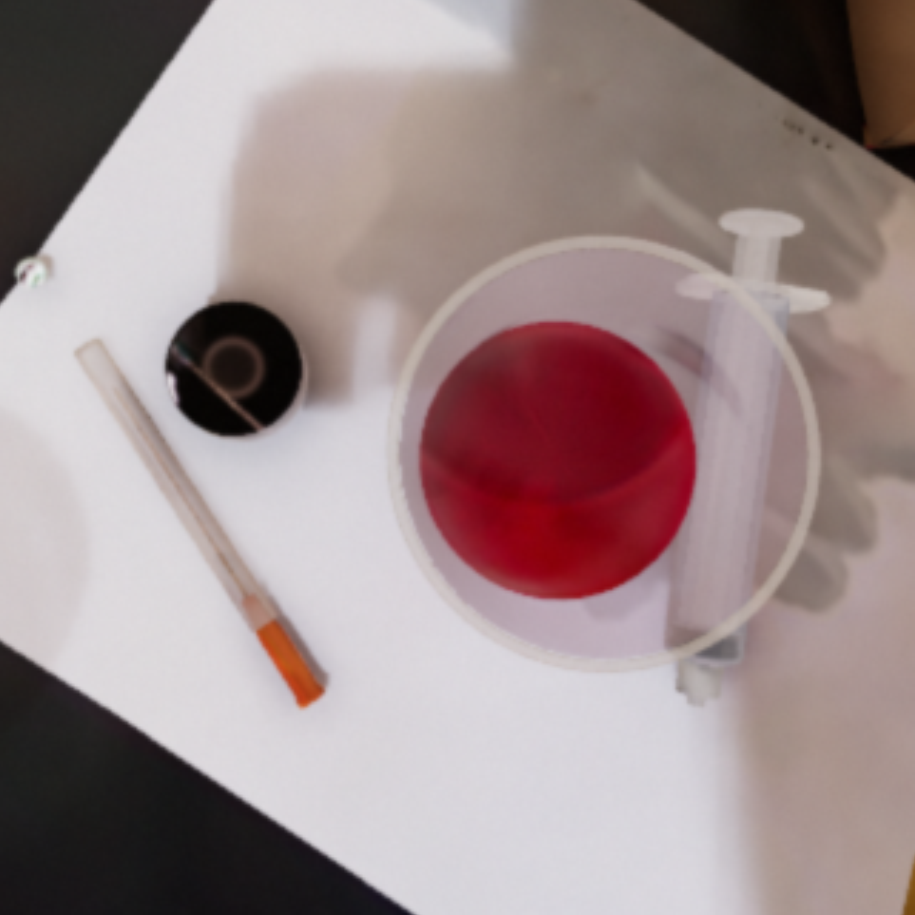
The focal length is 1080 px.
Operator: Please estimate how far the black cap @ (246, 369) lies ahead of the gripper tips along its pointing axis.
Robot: 0.156 m
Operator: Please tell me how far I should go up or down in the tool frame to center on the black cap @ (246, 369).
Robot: 0.011 m down
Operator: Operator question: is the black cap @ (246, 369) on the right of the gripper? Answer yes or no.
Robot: no
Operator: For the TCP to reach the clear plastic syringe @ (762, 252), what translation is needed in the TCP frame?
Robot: 0.091 m to the right, then 0.009 m up, then 0.178 m forward
